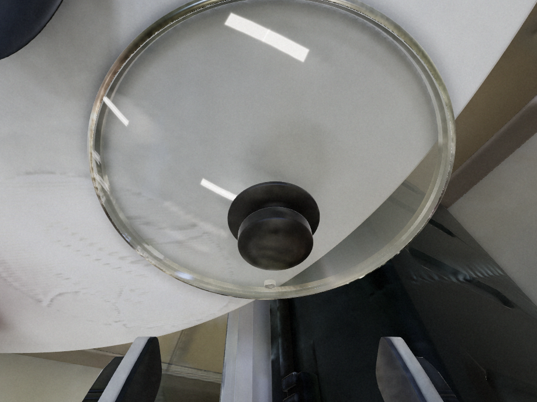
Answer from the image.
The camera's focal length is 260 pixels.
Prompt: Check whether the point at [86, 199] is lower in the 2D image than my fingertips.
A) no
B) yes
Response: A

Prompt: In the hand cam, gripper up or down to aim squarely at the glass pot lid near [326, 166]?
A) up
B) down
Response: A

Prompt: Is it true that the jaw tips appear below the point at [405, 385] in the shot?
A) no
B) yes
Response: A

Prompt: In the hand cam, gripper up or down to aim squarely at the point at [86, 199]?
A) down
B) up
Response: B

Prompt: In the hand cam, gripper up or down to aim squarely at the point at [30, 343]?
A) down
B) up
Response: A

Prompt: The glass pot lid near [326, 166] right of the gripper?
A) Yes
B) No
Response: A

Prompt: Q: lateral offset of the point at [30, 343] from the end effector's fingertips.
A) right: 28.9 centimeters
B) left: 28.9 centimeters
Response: B

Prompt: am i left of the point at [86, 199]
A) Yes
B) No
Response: B

